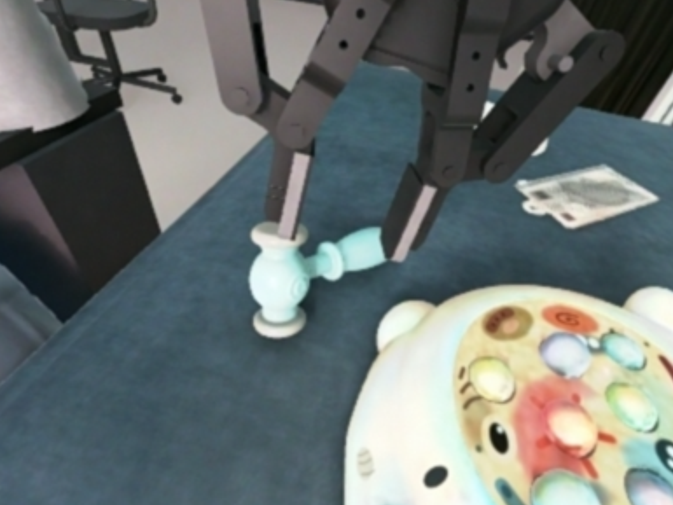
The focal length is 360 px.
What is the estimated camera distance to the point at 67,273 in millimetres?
491

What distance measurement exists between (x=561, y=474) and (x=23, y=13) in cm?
53.1

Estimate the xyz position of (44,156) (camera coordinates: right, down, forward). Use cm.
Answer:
(-29.4, -10.4, 39.0)

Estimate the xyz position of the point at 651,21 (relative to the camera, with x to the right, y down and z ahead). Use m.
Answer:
(0.641, -0.471, 0.625)

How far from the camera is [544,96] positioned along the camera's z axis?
109 mm

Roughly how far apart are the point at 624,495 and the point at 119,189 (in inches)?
22.37

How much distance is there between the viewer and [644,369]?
0.19 m

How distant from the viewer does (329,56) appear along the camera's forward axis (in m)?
0.10

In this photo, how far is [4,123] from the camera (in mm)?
367

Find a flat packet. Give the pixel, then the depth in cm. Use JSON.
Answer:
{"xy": [546, 196], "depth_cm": 38.7}

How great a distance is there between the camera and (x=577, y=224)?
0.35 metres

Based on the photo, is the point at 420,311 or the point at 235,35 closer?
the point at 235,35

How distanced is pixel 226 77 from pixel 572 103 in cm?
11.2

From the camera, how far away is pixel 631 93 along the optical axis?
0.68 m

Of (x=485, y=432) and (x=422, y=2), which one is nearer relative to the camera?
(x=422, y=2)

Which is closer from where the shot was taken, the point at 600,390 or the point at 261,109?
the point at 261,109

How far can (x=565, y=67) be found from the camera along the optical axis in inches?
4.06

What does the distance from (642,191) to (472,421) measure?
433 millimetres

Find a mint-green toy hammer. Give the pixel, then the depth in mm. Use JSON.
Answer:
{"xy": [282, 290], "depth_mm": 220}
